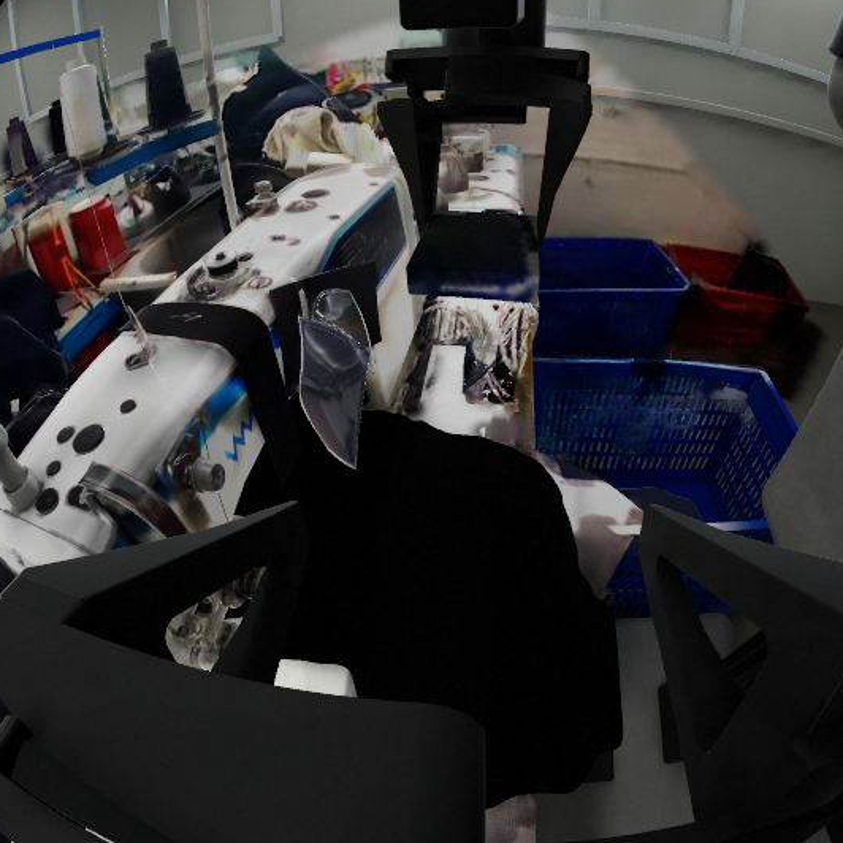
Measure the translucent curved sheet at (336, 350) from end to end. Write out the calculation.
Real size: about 11.3 cm
Edges: (335, 288), (339, 459)
Size in the image = sqrt((339 - 335)^2 + (459 - 288)^2) = 171 px
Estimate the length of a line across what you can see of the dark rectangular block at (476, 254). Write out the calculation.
Real size: about 5.8 cm
Edges: (414, 250), (538, 259)
Size in the image = sqrt((538 - 414)^2 + (259 - 250)^2) = 124 px
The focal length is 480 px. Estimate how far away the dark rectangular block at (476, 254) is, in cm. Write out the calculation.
Distance = focal length * real size / size in the image = 480 * 5.8 / 124 = 22.5 cm
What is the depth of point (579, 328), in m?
1.610
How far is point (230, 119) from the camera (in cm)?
78.0
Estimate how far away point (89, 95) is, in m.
0.338
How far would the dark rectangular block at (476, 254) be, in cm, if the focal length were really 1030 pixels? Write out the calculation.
Distance = focal length * real size / size in the image = 1030 * 5.8 / 124 = 48.2 cm
